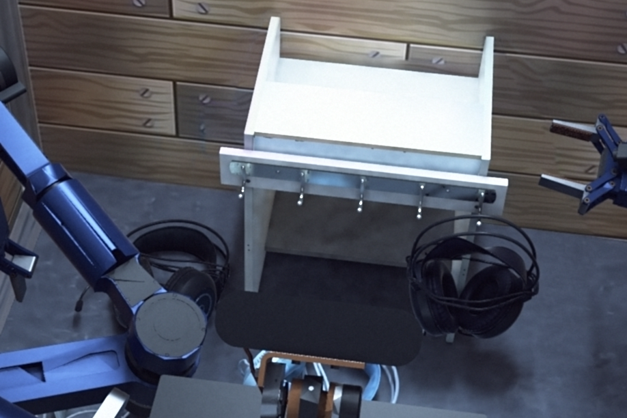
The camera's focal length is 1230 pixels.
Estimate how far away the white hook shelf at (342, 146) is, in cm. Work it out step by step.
Real size ≈ 36.6 cm
Edges: (219, 159), (490, 131)
Size in the image = √((490 - 219)² + (159 - 131)²) = 272 px
Depth = focal length · real size / size in the image = 1230 · 36.6 / 272 = 165.5 cm
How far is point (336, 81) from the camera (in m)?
1.837
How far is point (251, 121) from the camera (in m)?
1.649
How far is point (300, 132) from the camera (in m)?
1.634
